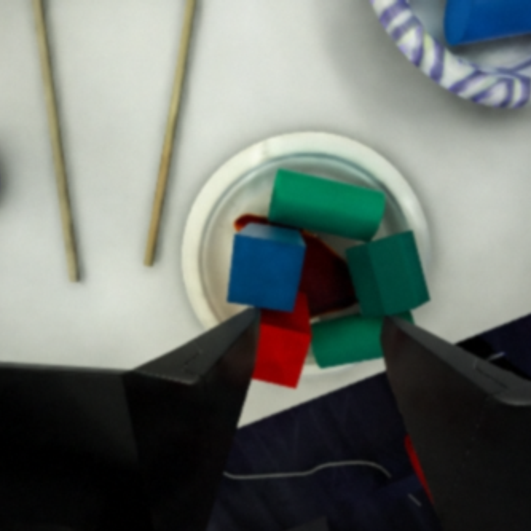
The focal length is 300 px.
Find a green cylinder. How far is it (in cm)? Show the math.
Pixel: (348, 208)
Edge pixels: (272, 194), (381, 218)
Size in the image = √((381 − 272)² + (218 − 194)²) = 112 px
Real size ≈ 5.9 cm
Depth = focal length × real size / size in the image = 300 × 5.9 / 112 = 15.8 cm
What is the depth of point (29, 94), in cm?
17.8
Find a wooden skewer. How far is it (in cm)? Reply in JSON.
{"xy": [45, 58], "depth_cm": 16.9}
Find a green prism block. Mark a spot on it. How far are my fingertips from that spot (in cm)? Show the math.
Where the fingertips would meet: pixel (321, 326), depth ≈ 10.9 cm
Green prism block: pixel (399, 268), depth ≈ 15.7 cm
Forward = object depth − fingertip depth = 15.7 − 10.9 = 4.8 cm
Right of the fingertips ≈ 4.7 cm
Down from the fingertips ≈ -2.3 cm
Distance = √(forward² + right² + down²) = √(4.8² + 4.7² + (-2.3)²) = 7.1 cm
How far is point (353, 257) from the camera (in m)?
0.168
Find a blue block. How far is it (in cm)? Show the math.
Pixel: (267, 265)
Edge pixels: (231, 261), (301, 271)
Size in the image = √((301 − 231)² + (271 − 261)²) = 71 px
Real size ≈ 2.9 cm
Depth = focal length × real size / size in the image = 300 × 2.9 / 71 = 12.3 cm
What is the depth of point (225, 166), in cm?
17.1
